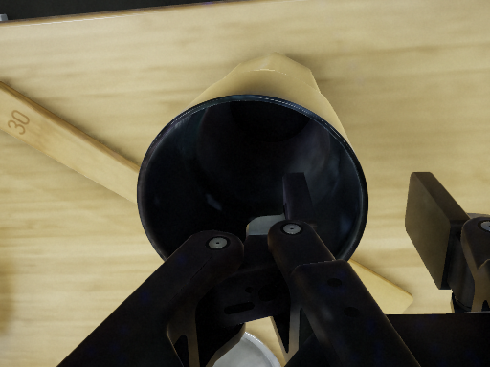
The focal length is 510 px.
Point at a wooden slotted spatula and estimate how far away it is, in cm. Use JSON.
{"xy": [119, 167], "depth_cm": 30.2}
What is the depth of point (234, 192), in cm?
23.7
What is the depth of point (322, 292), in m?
0.094
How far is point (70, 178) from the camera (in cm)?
32.2
